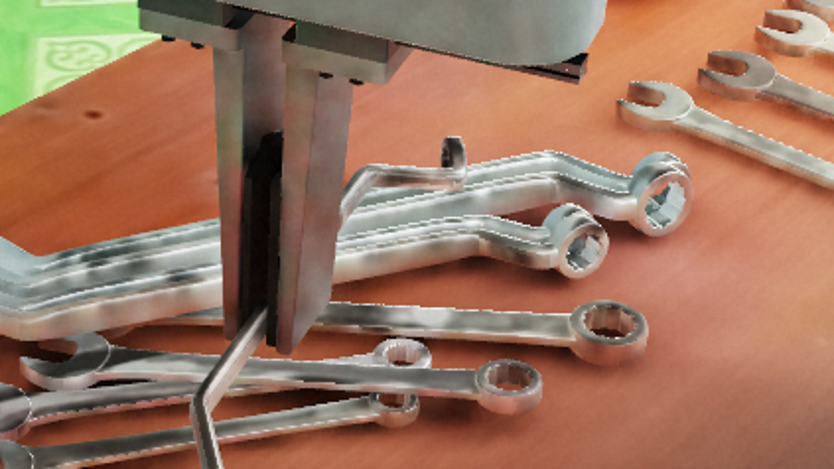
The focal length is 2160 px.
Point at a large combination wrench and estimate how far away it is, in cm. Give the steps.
Pixel: (590, 312)
Endpoints: (360, 303), (646, 337)
Span in the image = √((646 - 360)² + (337 - 303)²) = 288 px
True span ≈ 8.8 cm
Distance from the camera = focal length × true span / span in the image = 2160 × 8.8 / 288 = 66.0 cm
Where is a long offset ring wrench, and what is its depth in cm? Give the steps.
Pixel: (572, 192)
Endpoints: (398, 200), (693, 198)
Span in the image = √((693 - 398)² + (200 - 198)²) = 295 px
True span ≈ 10.0 cm
Distance from the camera = focal length × true span / span in the image = 2160 × 10.0 / 295 = 73.2 cm
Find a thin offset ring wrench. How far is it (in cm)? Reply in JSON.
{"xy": [243, 353], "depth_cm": 55.4}
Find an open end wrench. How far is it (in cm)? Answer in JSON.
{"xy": [813, 28], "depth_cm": 84.8}
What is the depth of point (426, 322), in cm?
65.8
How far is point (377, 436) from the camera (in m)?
0.619
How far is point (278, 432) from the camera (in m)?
0.612
